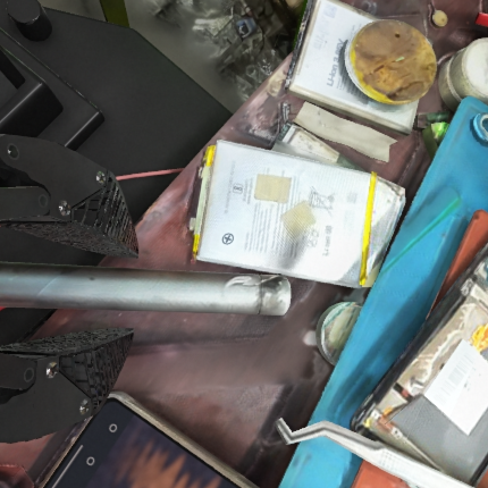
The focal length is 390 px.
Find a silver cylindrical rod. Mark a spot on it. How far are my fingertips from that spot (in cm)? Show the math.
Where the fingertips would meet: at (128, 292), depth ≈ 19.4 cm
Silver cylindrical rod: at (99, 293), depth ≈ 18.4 cm
Forward = object depth - fingertip depth = 18.4 - 19.4 = -1.0 cm
Right of the fingertips ≈ -1.0 cm
Down from the fingertips ≈ 0.0 cm
Total distance = sqrt(forward^2 + right^2 + down^2) = sqrt((-1.0)^2 + (-1.0)^2 + 0.0^2) = 1.4 cm
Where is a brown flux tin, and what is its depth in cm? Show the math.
Position in the image: (400, 59)
Edge pixels: (390, 19), (390, 104)
Size in pixels = 104 - 19 = 85 px
Actual size ≈ 5.2 cm
Distance = focal length * actual size / size in pixels = 390 * 5.2 / 85 = 23.9 cm
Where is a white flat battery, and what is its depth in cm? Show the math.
Position in the image: (289, 202)
Edge pixels: (193, 198), (390, 241)
Size in pixels = sqrt((390 - 193)^2 + (241 - 198)^2) = 202 px
Actual size ≈ 11.3 cm
Distance = focal length * actual size / size in pixels = 390 * 11.3 / 202 = 21.8 cm
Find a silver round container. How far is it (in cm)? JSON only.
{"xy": [479, 68], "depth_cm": 23.1}
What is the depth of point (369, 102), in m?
0.234
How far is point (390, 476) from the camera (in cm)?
18.8
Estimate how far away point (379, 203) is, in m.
0.224
